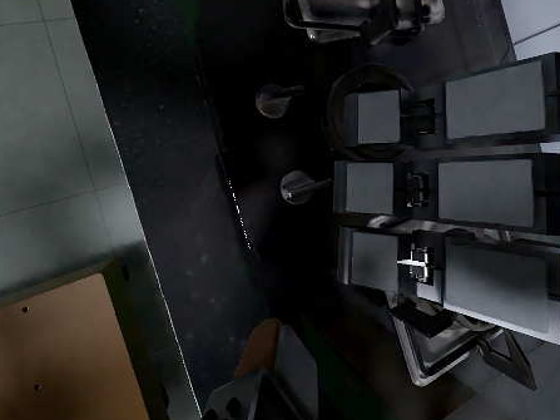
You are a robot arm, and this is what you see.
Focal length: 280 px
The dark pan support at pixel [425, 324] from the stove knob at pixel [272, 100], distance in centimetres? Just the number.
26.3
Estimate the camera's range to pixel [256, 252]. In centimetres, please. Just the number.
29.0
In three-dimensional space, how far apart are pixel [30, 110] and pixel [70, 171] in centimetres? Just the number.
23.2
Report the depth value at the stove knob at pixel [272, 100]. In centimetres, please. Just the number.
25.3
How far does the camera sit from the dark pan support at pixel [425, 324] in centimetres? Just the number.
29.8
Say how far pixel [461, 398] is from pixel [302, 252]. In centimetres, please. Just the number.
28.2
